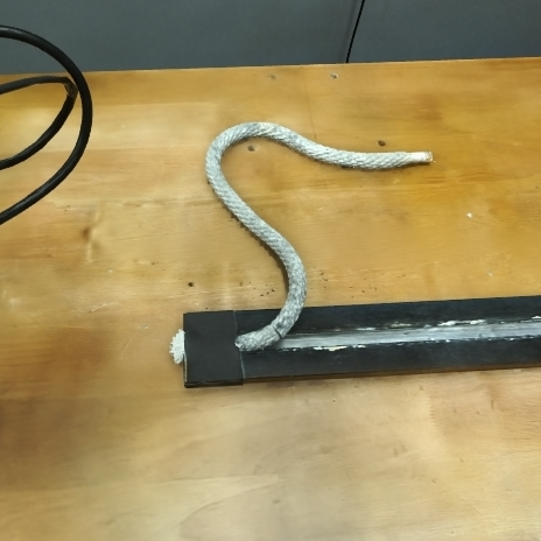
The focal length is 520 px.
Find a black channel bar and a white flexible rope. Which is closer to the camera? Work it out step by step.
Black channel bar: pixel (407, 335), depth: about 49.9 cm
White flexible rope: pixel (363, 160), depth: about 60.3 cm
Compare the depths: 49.9 < 60.3
Answer: black channel bar
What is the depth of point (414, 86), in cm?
69.3
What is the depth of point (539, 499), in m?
0.429
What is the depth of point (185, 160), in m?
0.619
